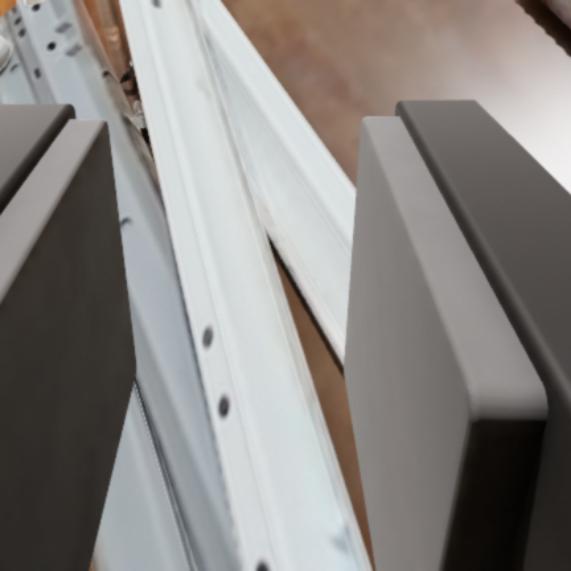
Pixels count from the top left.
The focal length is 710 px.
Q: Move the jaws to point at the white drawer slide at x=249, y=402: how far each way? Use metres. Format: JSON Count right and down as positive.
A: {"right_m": 0.001, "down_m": 0.071}
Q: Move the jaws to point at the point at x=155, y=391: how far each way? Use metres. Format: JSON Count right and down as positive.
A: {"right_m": -0.023, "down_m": 0.084}
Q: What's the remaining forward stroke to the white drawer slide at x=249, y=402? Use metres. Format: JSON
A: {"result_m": 0.061}
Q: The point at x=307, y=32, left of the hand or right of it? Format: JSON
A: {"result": "right"}
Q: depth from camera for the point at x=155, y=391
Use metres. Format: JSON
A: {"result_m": 0.179}
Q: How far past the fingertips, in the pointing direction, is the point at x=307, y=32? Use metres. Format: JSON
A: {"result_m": 0.183}
